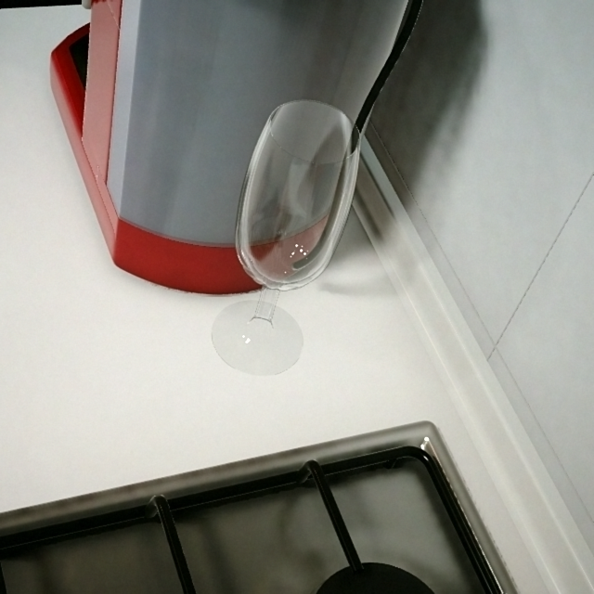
Question: Check which of point (34, 5) and the clear champagne glass @ (310, 154) is farther from the camera.
[A] the clear champagne glass @ (310, 154)
[B] point (34, 5)
Answer: [B]

Question: Check which of point (191, 301) and point (218, 529) is farther from the camera.
[A] point (191, 301)
[B] point (218, 529)
Answer: [A]

Question: How far does point (283, 409) lie from the point of view of this shot?
[A] 73.8 cm
[B] 33.6 cm
[C] 7.0 cm
[D] 15.3 cm
Answer: [A]

Question: What is the Euclidean distance between the clear champagne glass @ (310, 154) and point (283, 409)?
[A] 36.4 cm
[B] 18.1 cm
[C] 9.0 cm
[D] 73.1 cm
Answer: [B]

Question: At what distance from the camera does point (458, 359) appear?
[A] 109.9 cm
[B] 54.1 cm
[C] 77.1 cm
[D] 156.6 cm
Answer: [C]

